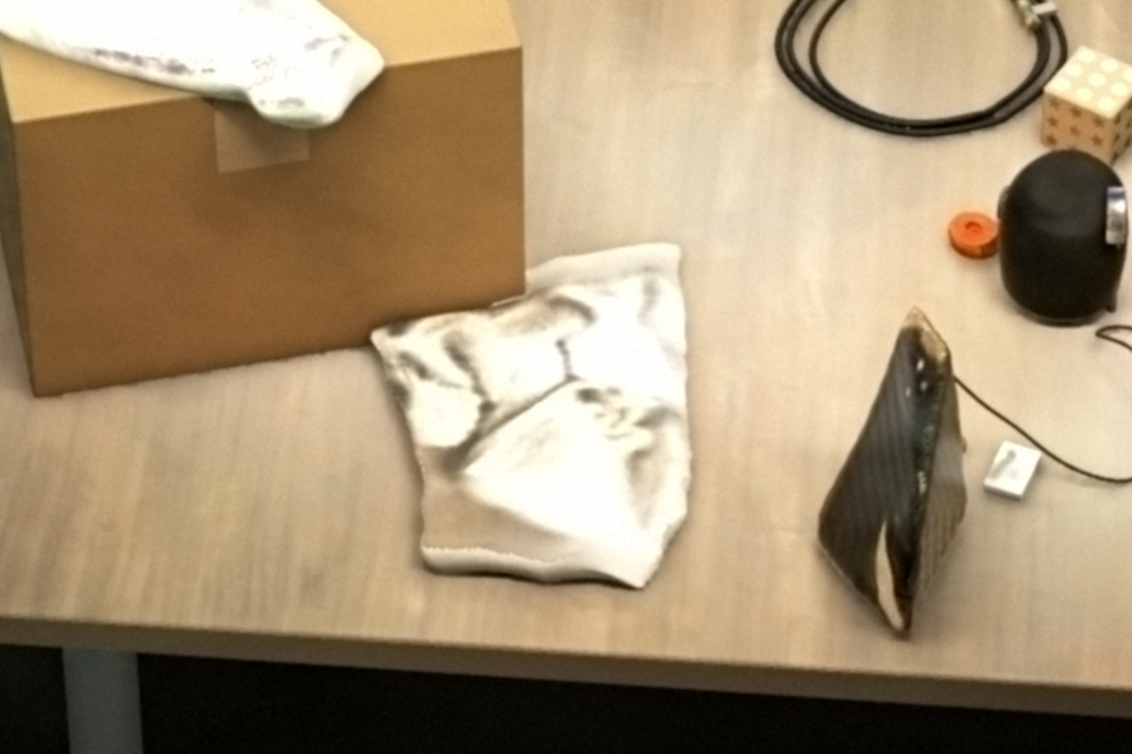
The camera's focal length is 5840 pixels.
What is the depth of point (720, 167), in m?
4.238
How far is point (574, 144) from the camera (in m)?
4.258
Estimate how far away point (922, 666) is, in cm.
387.6
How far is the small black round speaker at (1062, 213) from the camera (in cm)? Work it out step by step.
Real span ≈ 12.0 cm
Endpoints: (1062, 149), (1062, 320)
Span in pixels = 320 - 149 = 171 px
Depth = focal length × real span / span in pixels = 5840 × 12.0 / 171 = 409.8 cm
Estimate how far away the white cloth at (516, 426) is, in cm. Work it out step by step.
Real span ≈ 19.3 cm
Endpoints: (410, 436), (686, 412)
Span in pixels = √((686 - 410)² + (436 - 412)²) = 277 px
Depth = focal length × real span / span in pixels = 5840 × 19.3 / 277 = 406.9 cm
